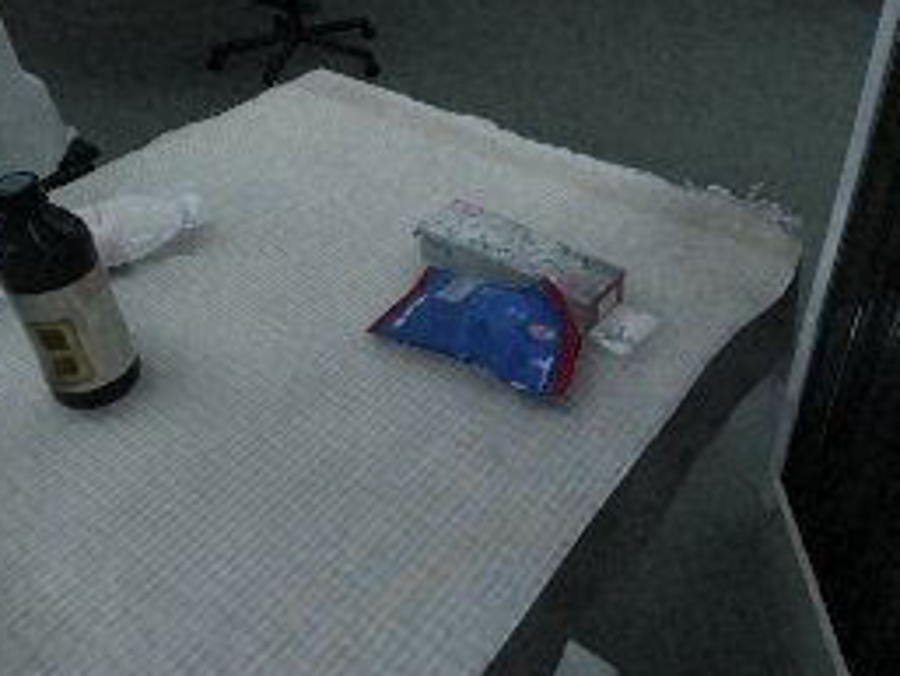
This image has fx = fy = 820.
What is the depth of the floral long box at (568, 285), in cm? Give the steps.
Real span ≈ 22.8 cm
Opposite edges: (434, 217), (653, 329)
Span in the image = √((653 − 434)² + (329 − 217)²) = 246 px
Depth = focal length × real span / span in the image = 820 × 22.8 / 246 = 76.0 cm
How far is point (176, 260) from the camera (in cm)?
78.9
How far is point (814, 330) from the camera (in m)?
1.162
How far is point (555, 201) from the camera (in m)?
0.862
